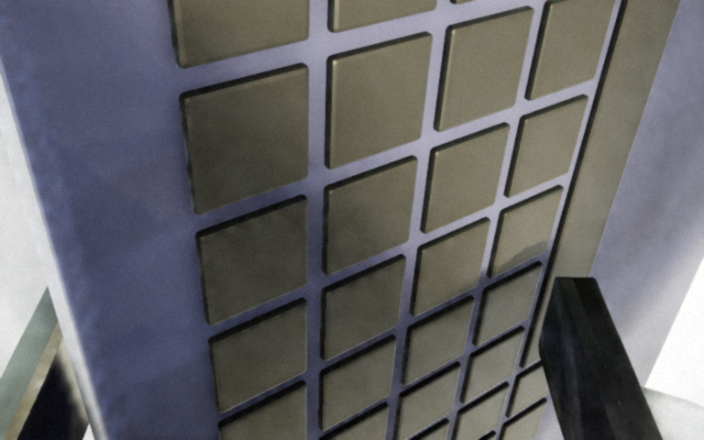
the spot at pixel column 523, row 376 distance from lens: 16.9 centimeters
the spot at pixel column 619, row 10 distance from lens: 11.4 centimeters
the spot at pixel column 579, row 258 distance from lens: 15.2 centimeters
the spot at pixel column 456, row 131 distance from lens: 10.7 centimeters
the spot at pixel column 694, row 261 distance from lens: 20.1 centimeters
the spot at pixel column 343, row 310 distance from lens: 11.2 centimeters
